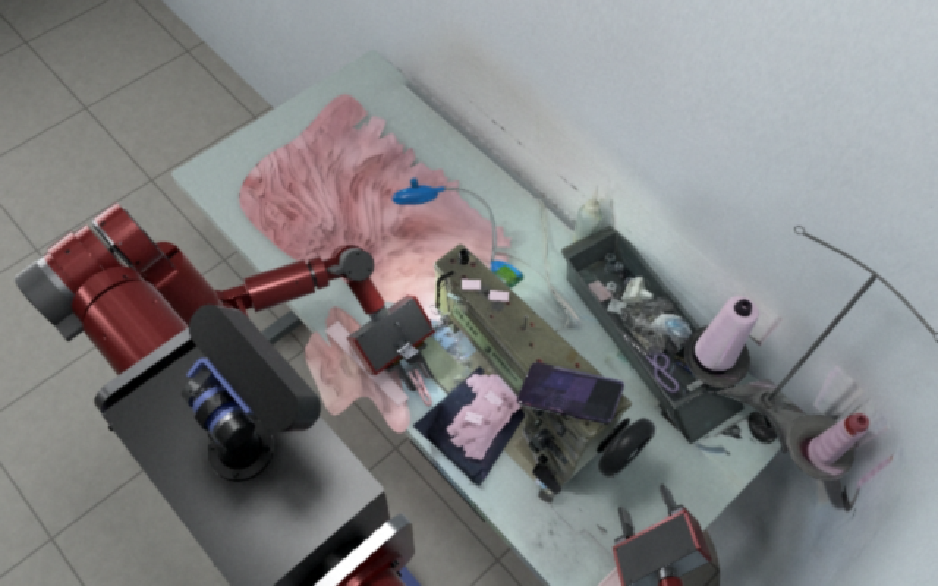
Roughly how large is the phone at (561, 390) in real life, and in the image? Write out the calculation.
True span ~ 15.8 cm
Edges: (523, 382), (618, 403)
Apparent span = sqrt((618 - 523)**2 + (403 - 382)**2) = 97 px
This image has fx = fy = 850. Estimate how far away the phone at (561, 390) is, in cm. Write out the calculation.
Depth = focal length * true span / apparent span = 850 * 15.8 / 97 = 138.5 cm
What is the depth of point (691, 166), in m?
1.506
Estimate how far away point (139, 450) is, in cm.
94.4
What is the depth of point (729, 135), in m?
1.388
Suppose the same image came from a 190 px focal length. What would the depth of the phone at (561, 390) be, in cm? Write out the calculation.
Depth = focal length * true span / apparent span = 190 * 15.8 / 97 = 30.9 cm
